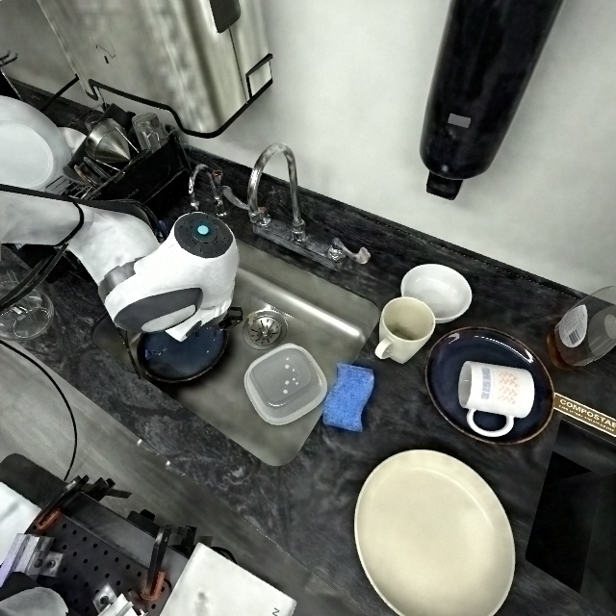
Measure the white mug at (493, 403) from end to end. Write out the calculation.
Physical size ≈ 11.8 cm
Edge pixels: (489, 436), (499, 365)
Size in the image = √((499 - 489)² + (436 - 365)²) = 72 px
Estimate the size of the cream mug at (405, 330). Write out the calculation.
Physical size ≈ 13.1 cm
Edge pixels: (398, 362), (413, 297)
Size in the image = √((413 - 398)² + (362 - 297)²) = 67 px
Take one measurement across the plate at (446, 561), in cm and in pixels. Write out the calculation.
Physical size ≈ 22.7 cm
Edge pixels: (354, 532), (511, 532)
Size in the image = 511 - 354 = 157 px
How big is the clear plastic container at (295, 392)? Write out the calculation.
Physical size ≈ 17.6 cm
Edge pixels: (252, 403), (318, 365)
Size in the image = √((318 - 252)² + (403 - 365)²) = 76 px
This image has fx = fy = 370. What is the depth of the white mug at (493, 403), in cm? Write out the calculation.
Distance = focal length × physical size / size in the image = 370 × 11.8 / 72 = 60.6 cm
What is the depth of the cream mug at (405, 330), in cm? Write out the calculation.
Distance = focal length × physical size / size in the image = 370 × 13.1 / 67 = 72.3 cm
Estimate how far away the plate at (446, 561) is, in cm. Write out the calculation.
Distance = focal length × physical size / size in the image = 370 × 22.7 / 157 = 53.5 cm
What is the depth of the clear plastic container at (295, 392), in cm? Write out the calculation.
Distance = focal length × physical size / size in the image = 370 × 17.6 / 76 = 85.7 cm
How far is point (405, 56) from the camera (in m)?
0.53
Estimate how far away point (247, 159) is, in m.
0.89
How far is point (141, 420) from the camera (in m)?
0.68
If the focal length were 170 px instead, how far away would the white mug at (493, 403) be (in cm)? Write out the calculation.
Distance = focal length × physical size / size in the image = 170 × 11.8 / 72 = 27.9 cm
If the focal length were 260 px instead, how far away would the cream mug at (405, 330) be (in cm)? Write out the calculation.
Distance = focal length × physical size / size in the image = 260 × 13.1 / 67 = 50.8 cm
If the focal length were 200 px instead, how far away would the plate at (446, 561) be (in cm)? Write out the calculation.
Distance = focal length × physical size / size in the image = 200 × 22.7 / 157 = 28.9 cm
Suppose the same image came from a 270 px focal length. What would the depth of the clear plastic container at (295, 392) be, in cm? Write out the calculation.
Distance = focal length × physical size / size in the image = 270 × 17.6 / 76 = 62.5 cm
